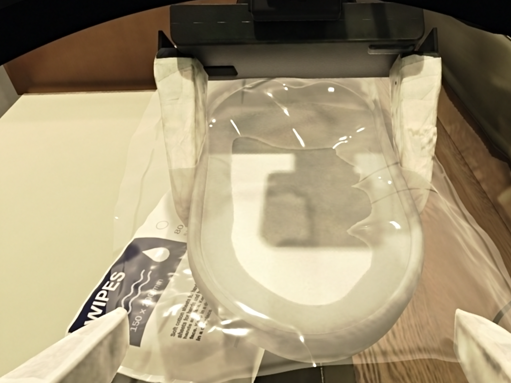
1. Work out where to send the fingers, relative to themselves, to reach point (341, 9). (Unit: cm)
2.0cm to the right / 10.8cm up / 6.5cm forward
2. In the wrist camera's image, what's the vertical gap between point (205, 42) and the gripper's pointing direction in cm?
9.5cm up
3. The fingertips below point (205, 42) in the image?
yes
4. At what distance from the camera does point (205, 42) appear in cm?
17.0cm
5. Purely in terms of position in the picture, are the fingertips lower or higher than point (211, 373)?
higher
